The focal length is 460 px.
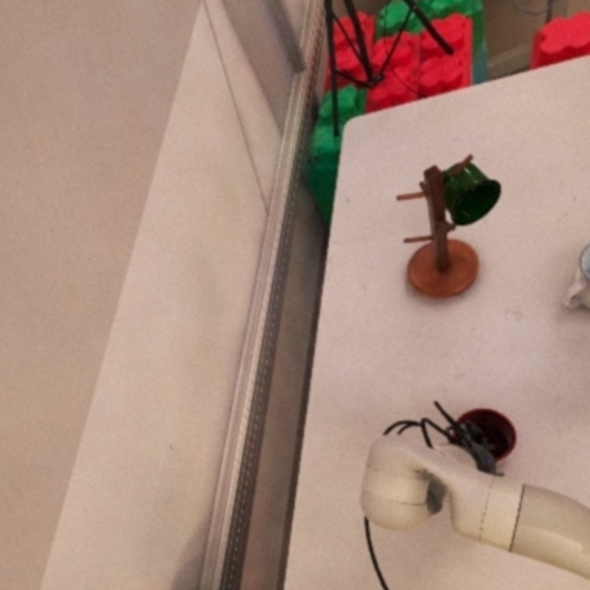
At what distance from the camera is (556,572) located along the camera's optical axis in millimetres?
770

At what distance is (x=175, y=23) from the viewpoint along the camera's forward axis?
107.7cm

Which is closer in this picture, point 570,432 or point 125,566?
point 125,566

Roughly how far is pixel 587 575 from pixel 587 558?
0.02 metres

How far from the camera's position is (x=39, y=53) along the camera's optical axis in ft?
2.33

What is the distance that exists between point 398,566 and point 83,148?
93.7 cm

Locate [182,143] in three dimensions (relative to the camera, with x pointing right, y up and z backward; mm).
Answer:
(-257, 310, -1055)

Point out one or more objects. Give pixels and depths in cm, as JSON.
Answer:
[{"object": "brown wooden mug stand", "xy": [430, 269], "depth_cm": 112.2}, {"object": "green mug", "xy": [475, 203], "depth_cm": 97.7}]

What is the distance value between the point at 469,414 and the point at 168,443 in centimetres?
58.5

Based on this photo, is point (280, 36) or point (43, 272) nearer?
point (43, 272)

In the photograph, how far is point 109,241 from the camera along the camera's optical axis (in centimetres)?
80.1

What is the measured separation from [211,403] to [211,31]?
0.89m

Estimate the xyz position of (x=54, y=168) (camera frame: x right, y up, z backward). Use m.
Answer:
(-0.373, 0.184, -0.706)

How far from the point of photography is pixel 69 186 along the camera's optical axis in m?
0.73

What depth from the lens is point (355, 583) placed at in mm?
839

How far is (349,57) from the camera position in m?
1.68

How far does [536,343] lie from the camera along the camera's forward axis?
0.99 m

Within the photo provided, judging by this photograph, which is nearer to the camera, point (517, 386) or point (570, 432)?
point (570, 432)
